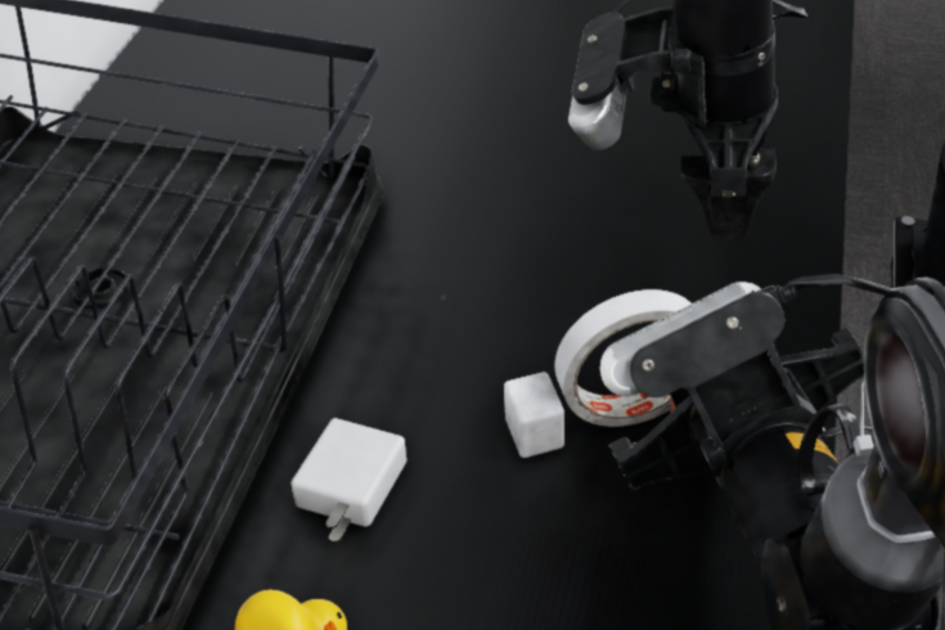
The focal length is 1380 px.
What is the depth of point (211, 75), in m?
1.11
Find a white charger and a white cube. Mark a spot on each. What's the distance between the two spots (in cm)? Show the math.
White charger: at (347, 462), depth ≈ 77.6 cm
White cube: at (545, 424), depth ≈ 79.7 cm
Difference in the image plane ≈ 11.1 cm
Depth difference = 79.7 - 77.6 = 2.1 cm
Total distance = √(difference in the image plane² + depth difference²) = √(11.1² + 2.1²) = 11.3 cm
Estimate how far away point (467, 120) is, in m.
1.07
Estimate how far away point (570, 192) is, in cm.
100.8
